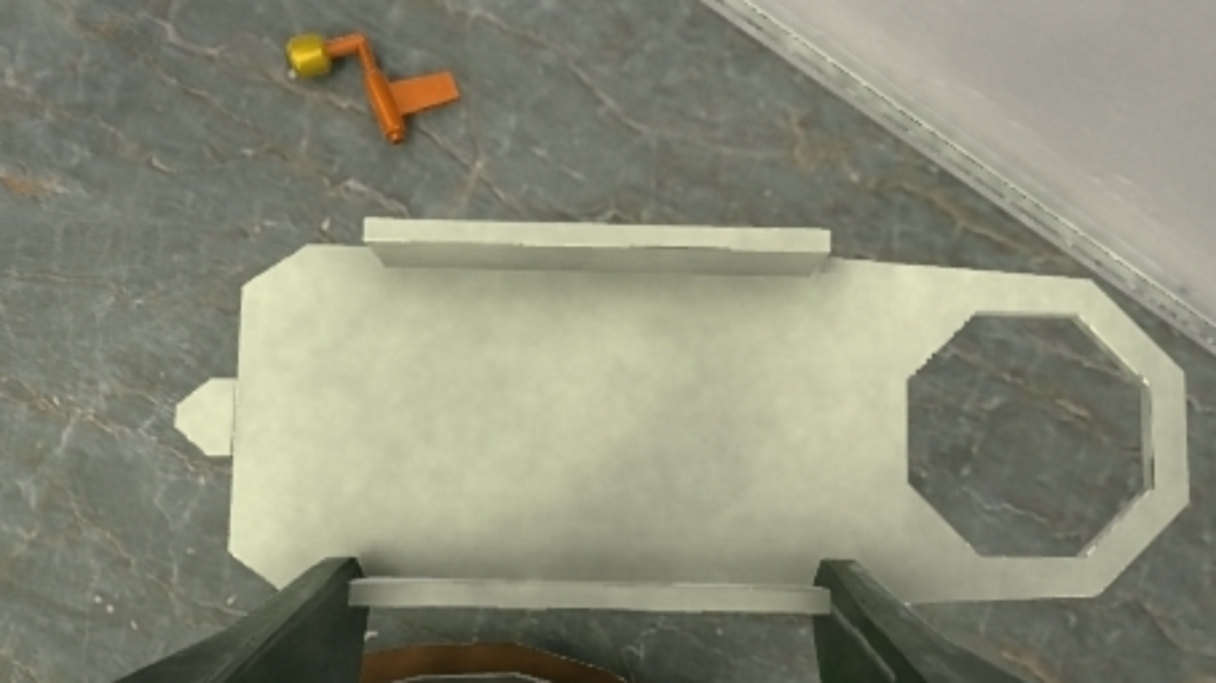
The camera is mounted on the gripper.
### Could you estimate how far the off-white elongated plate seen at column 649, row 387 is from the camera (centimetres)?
15.7 cm

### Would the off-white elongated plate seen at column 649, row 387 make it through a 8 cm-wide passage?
yes

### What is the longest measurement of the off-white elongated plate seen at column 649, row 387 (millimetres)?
182 mm

